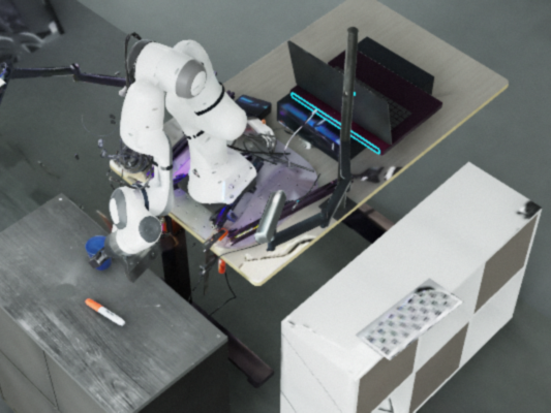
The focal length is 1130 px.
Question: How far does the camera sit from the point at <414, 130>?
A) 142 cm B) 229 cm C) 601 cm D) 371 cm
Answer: D

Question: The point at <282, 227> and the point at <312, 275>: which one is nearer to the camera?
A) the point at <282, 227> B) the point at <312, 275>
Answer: A

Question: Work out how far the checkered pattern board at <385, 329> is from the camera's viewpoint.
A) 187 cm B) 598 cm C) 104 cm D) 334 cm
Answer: D

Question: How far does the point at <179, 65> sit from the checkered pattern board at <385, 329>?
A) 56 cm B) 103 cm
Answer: B

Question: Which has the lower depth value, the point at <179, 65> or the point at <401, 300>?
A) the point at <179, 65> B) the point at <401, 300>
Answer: A

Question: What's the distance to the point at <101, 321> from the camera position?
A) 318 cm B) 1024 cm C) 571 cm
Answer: A

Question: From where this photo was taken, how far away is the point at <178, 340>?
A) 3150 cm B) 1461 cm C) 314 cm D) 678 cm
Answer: C

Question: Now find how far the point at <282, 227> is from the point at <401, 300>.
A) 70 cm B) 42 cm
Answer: B

